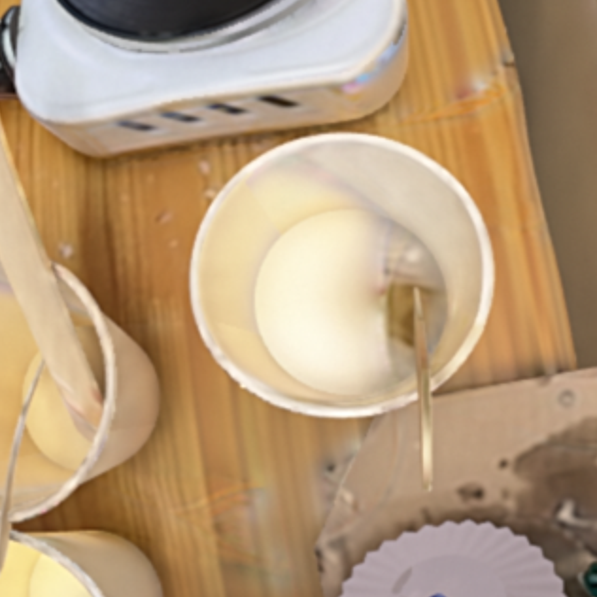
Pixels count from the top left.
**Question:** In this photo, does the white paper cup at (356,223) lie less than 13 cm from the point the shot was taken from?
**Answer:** no

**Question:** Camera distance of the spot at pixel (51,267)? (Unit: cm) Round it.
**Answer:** 20 cm

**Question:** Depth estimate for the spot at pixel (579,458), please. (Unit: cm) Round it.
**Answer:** 26 cm

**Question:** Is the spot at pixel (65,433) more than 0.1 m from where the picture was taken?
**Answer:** yes

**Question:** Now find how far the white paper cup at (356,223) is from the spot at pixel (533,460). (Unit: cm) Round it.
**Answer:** 11 cm

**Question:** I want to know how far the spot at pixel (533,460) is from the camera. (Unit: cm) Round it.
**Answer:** 26 cm

